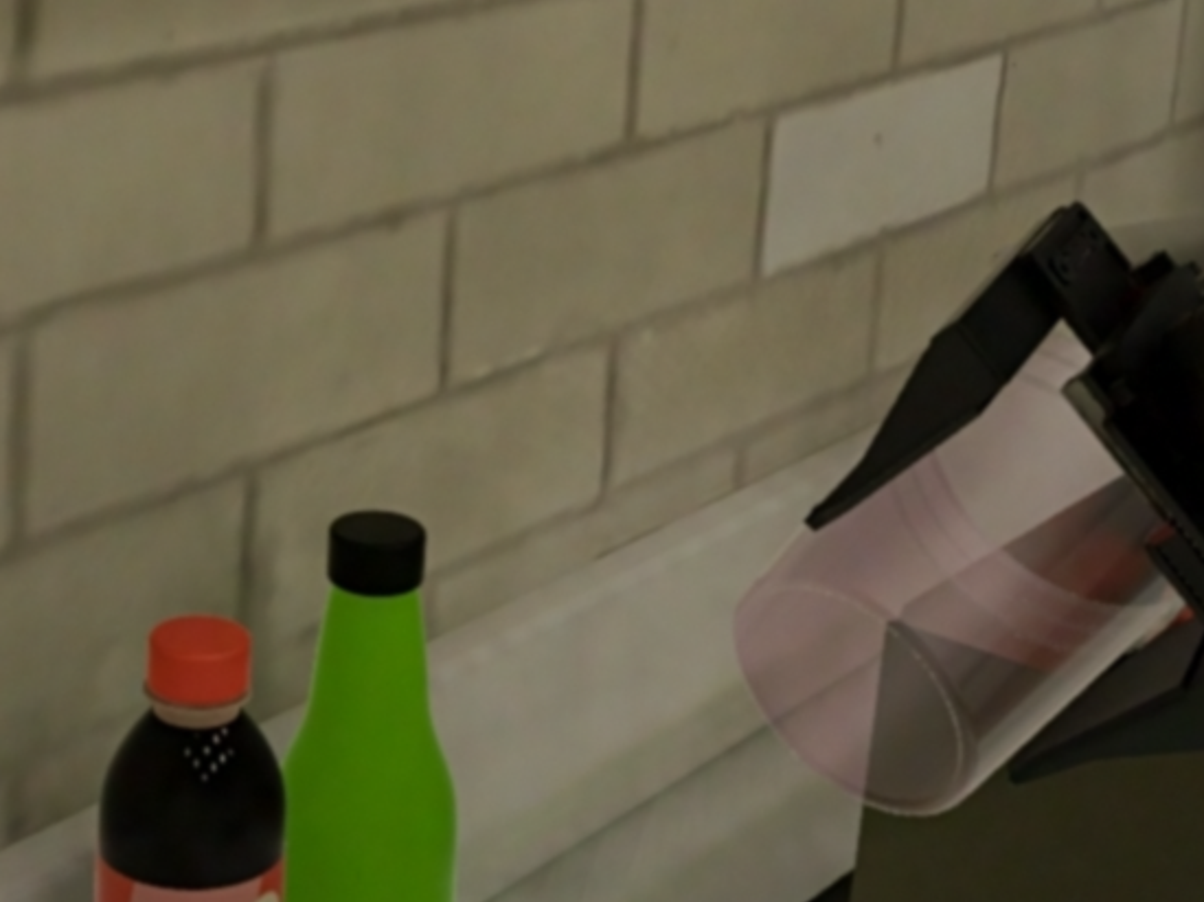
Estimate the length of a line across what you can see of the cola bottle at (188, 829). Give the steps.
Actual size ≈ 5.4 cm
Endpoints: (96, 827), (284, 833)
Apparent size = sqrt((284 - 96)^2 + (833 - 827)^2) = 188 px
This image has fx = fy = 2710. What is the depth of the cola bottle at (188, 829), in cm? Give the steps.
Distance = focal length * actual size / apparent size = 2710 * 5.4 / 188 = 77.8 cm
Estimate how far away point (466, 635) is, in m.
0.996
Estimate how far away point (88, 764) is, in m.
0.851
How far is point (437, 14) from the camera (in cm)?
91.9
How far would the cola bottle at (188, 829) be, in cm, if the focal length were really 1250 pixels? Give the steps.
Distance = focal length * actual size / apparent size = 1250 * 5.4 / 188 = 35.9 cm
